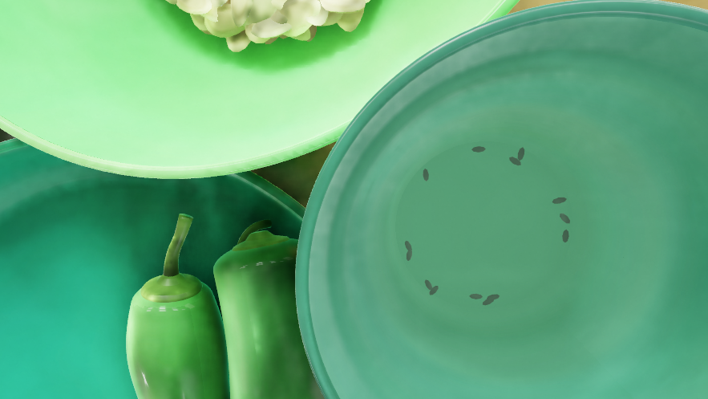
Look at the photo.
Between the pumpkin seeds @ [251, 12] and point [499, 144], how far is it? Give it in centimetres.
Around 8.2 centimetres.
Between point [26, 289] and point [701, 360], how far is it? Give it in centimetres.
Around 17.8 centimetres.
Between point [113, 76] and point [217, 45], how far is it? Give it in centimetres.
Around 3.6 centimetres.
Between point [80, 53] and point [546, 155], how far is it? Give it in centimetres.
Around 13.3 centimetres.
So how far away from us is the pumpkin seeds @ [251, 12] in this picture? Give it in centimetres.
Around 13.3 centimetres.
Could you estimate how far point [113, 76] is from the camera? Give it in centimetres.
Around 12.3 centimetres.
